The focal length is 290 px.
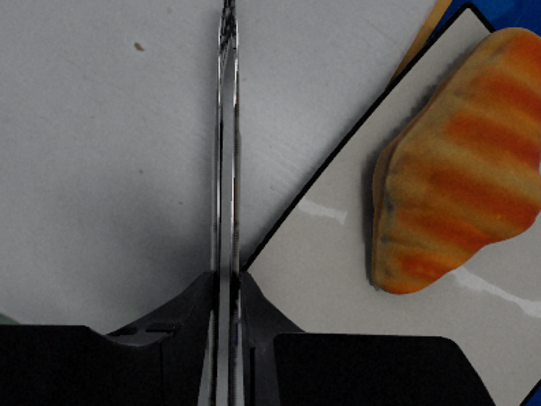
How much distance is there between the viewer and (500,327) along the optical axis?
0.219m

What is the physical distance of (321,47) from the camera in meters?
0.201

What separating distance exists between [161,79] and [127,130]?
0.040m

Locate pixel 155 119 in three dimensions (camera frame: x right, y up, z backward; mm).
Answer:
(-80, 55, -186)

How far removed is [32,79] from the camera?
0.565ft

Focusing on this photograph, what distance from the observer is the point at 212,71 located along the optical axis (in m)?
0.191

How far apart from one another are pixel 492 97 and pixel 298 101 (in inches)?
3.98

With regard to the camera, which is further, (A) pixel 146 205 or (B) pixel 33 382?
(A) pixel 146 205

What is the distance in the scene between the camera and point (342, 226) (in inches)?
7.74

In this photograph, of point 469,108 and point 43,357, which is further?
point 469,108

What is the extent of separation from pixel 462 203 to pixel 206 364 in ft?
0.623

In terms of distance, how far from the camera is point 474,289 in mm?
219

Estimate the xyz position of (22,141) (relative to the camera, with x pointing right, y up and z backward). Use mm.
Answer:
(-167, 41, -173)

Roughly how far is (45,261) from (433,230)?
0.245 meters

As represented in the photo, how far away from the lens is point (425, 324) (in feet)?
0.696

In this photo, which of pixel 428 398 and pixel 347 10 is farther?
pixel 347 10

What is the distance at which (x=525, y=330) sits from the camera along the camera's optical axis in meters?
0.220
